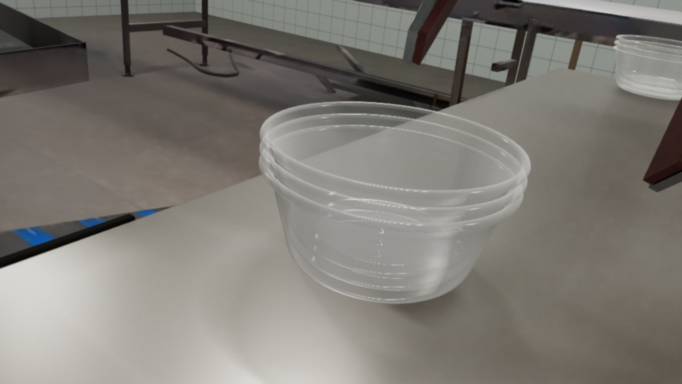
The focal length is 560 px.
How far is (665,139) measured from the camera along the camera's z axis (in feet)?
0.659

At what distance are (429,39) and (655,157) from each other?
9.2 cm

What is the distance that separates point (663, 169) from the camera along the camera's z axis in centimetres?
18.8

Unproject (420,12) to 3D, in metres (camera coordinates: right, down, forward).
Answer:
(0.027, -0.062, 0.193)

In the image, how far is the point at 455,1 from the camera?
0.214 metres

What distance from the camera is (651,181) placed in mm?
198

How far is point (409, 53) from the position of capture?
206 mm

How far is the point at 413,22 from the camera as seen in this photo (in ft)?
0.630

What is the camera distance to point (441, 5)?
0.194 m

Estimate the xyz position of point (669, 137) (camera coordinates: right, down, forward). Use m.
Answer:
(0.117, -0.020, 0.199)

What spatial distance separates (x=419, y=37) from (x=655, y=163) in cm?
9.5

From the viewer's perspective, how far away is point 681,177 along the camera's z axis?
0.184 meters

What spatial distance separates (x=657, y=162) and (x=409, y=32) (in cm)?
9.9

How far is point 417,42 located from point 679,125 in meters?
0.096

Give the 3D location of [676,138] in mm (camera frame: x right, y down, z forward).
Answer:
(115, -18, 192)

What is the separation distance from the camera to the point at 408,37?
0.196 m
